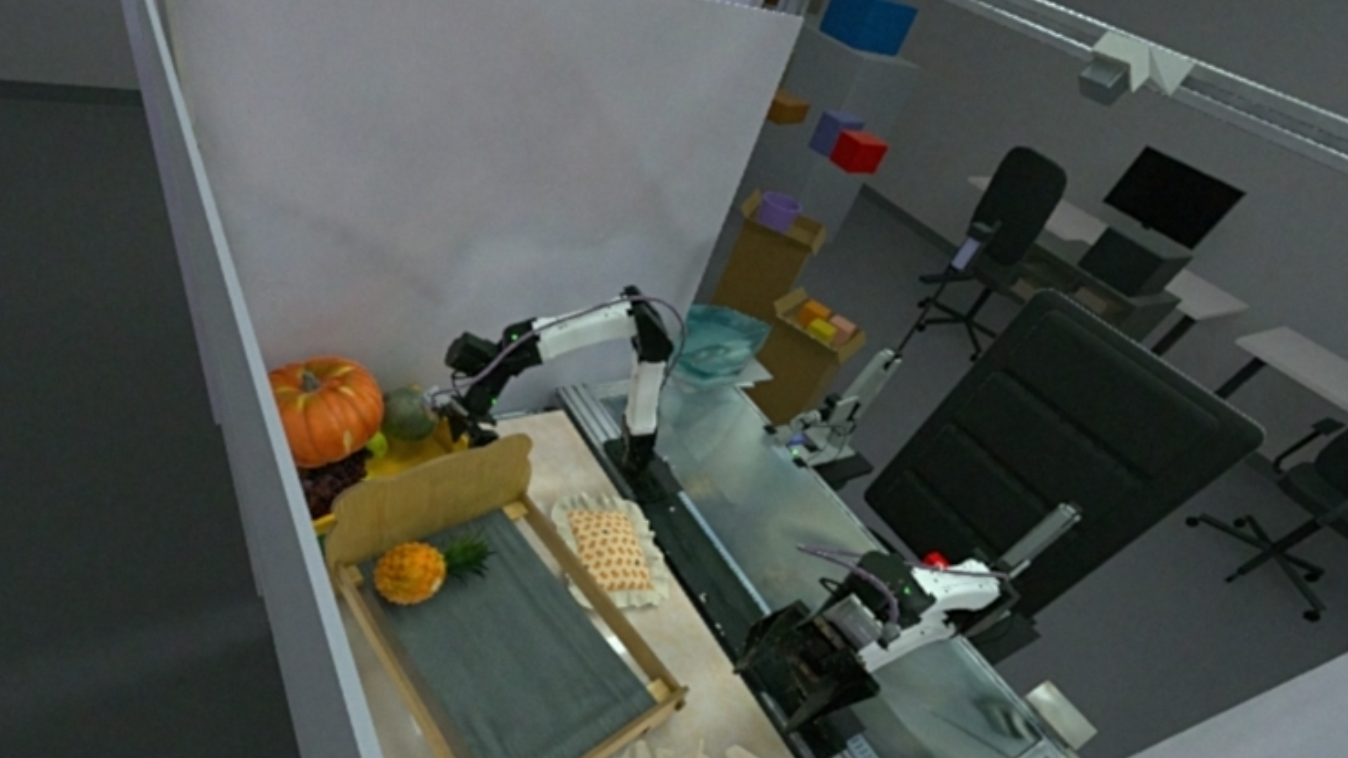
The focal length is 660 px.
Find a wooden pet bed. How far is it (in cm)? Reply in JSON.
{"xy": [499, 689], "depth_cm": 101.5}
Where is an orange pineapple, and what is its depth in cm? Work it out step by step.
Pixel: (415, 579)
Edges: (376, 584), (487, 547)
Apparent size = sqrt((487 - 376)^2 + (584 - 547)^2) = 117 px
Real size: about 19.8 cm
Distance = focal length * real size / apparent size = 660 * 19.8 / 117 = 111.7 cm
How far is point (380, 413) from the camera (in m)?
1.250
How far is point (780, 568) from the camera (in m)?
1.433
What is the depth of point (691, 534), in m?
1.436
